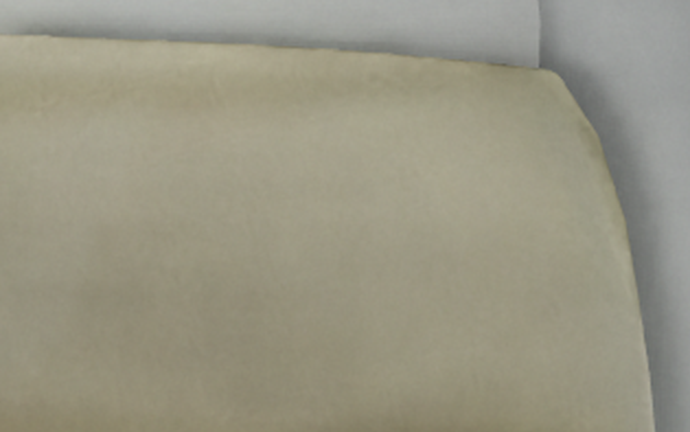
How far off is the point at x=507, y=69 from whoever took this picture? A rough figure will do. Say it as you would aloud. Thirteen centimetres.
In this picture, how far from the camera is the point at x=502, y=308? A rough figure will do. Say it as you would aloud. Thirteen centimetres.
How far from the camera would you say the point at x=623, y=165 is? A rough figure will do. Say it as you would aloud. Fourteen centimetres.
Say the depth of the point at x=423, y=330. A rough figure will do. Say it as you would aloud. Thirteen centimetres.
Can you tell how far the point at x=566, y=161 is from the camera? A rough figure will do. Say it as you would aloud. Thirteen centimetres.
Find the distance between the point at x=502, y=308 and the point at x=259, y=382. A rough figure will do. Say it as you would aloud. Two centimetres.
